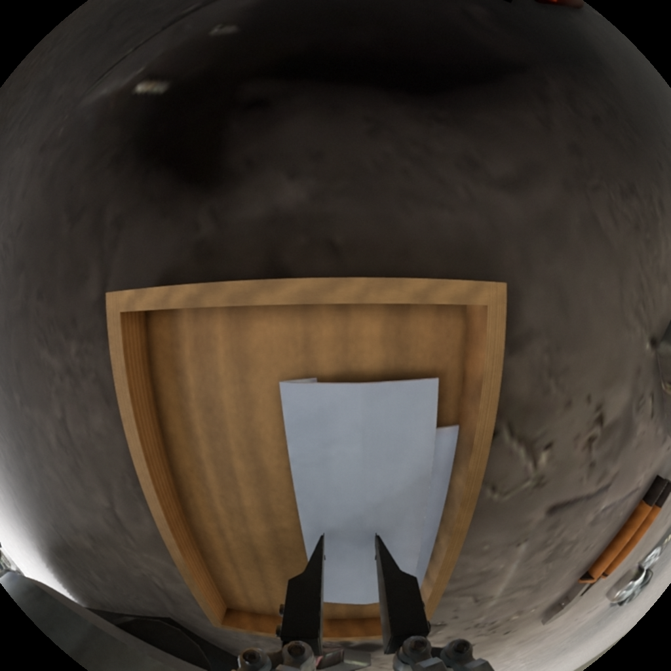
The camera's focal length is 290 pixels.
Operator: does the camera sit more than 2 inches from the wooden tray located at (478, 377)
Robot: Yes
Operator: Which one's further back, the spot at (394, 611) or the spot at (229, 520)? Reply in plain English.
Robot: Given the spot at (394, 611) and the spot at (229, 520), the farther one from the lens is the spot at (229, 520).
Operator: Estimate how far from the lens the spot at (437, 281) is. I need it in inches. Reply in plain English.
Robot: The camera sees the spot at (437, 281) at a depth of 3.4 inches.
Operator: How far do you reckon the spot at (229, 520) is from the wooden tray located at (478, 377)? I need it in inches. Reply in plain English.
Robot: The segment joining the spot at (229, 520) and the wooden tray located at (478, 377) has a length of 5.3 inches.
Operator: i need the depth for the spot at (154, 439)
I need it in inches. Reply in plain English.
Robot: From the look of it, the spot at (154, 439) is 4.2 inches from the camera.
Operator: Could you estimate how far the spot at (198, 319) is from the camera? I need it in inches. Reply in plain English.
Robot: In this image, the depth of the spot at (198, 319) is roughly 4.2 inches.
